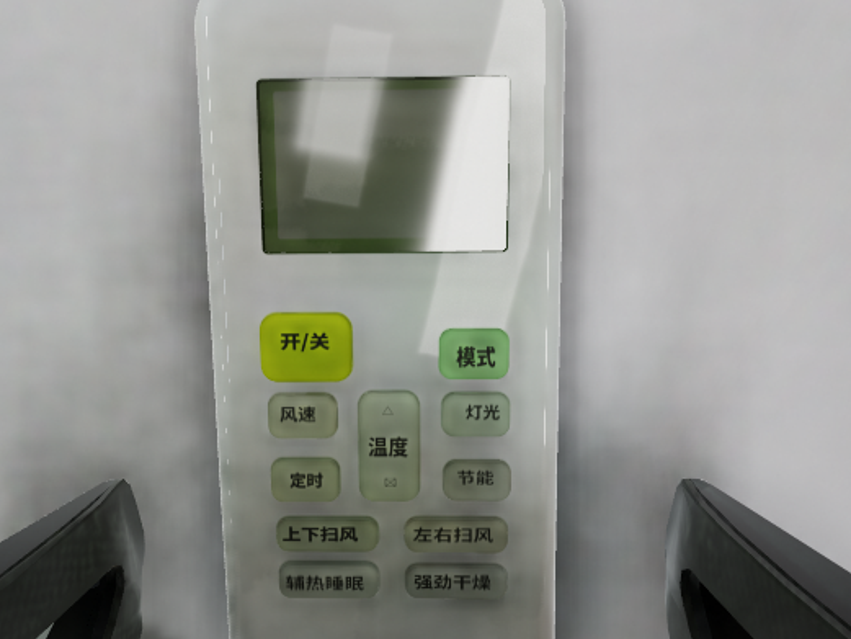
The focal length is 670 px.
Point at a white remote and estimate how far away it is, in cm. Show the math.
Position in the image: (379, 379)
Edge pixels: (212, 336), (560, 336)
Apparent span = 560 - 212 = 348 px
Actual span ≈ 5.3 cm
Distance = focal length × actual span / apparent span = 670 × 5.3 / 348 = 10.2 cm
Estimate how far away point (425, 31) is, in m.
0.096
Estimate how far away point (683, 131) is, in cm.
11.3
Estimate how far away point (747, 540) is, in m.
0.076
